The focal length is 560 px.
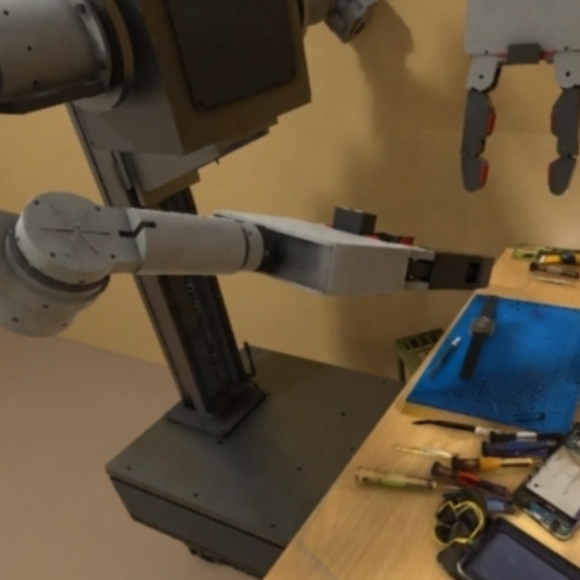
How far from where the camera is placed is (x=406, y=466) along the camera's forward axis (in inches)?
25.70

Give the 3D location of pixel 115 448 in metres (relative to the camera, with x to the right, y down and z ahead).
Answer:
(-0.566, 0.570, 1.973)

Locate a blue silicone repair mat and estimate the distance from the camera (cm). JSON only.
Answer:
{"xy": [561, 353], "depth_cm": 78.3}

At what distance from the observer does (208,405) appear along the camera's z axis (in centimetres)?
129.0

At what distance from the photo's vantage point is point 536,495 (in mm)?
558

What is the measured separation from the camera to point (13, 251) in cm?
41.8

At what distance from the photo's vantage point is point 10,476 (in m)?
1.954

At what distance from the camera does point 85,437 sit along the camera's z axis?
2061mm

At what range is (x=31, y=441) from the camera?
2.101 metres

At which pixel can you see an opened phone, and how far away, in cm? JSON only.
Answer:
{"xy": [562, 474], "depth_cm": 57.8}

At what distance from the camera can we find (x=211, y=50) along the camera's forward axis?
83.1 cm

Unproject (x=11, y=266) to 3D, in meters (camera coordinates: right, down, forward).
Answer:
(-0.178, -0.007, 0.421)
